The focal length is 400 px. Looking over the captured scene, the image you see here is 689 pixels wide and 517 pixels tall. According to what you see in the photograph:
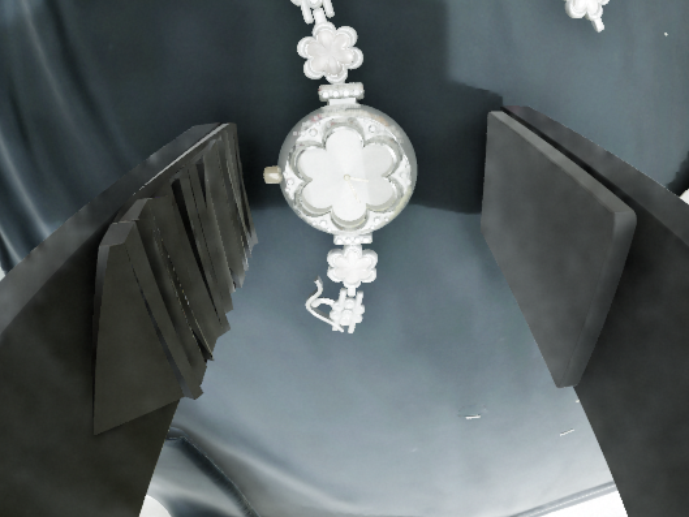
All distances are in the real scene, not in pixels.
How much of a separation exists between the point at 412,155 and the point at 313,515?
21.1cm

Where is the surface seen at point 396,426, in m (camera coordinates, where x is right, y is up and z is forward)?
(0.019, -0.064, 0.141)

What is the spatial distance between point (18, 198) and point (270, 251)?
0.084 m

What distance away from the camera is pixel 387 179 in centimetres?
7.7

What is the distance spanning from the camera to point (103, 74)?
75 millimetres

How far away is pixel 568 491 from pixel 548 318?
22.6 cm

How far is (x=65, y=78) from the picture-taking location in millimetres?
74

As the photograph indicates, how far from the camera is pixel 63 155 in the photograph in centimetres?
8.6

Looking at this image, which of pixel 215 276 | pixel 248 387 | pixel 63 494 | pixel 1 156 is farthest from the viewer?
pixel 248 387

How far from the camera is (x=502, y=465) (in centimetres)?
16.3

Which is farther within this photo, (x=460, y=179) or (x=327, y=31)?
(x=460, y=179)

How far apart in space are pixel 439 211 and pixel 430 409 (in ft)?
0.258

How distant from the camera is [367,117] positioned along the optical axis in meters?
0.071

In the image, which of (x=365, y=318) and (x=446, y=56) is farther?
(x=365, y=318)

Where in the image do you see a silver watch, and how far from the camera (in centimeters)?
[353, 195], 8.1 centimeters

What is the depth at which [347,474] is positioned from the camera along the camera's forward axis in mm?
165

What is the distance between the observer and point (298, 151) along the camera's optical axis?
7.5cm

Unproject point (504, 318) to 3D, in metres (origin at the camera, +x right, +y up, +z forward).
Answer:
(0.047, -0.018, 0.110)
